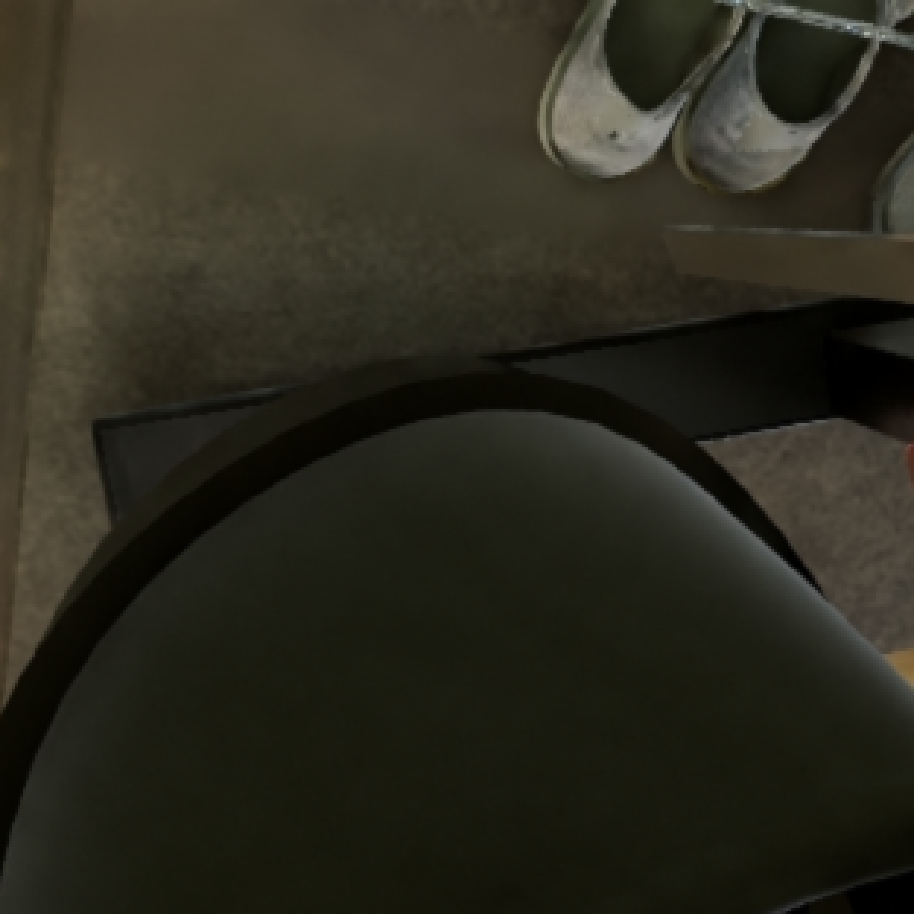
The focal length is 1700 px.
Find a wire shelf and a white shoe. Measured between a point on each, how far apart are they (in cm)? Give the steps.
Wire shelf: pixel (819, 16), depth ~ 96.5 cm
White shoe: pixel (585, 115), depth ~ 102.5 cm
Difference across the image ~ 13.9 cm
Depth difference = 102.5 - 96.5 = 6.0 cm
Total distance = sqrt(difference across the image**2 + depth difference**2) = sqrt(13.9**2 + 6.0**2) = 15.1 cm
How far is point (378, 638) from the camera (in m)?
0.136
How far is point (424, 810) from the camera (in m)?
0.125
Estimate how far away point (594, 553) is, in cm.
13.6
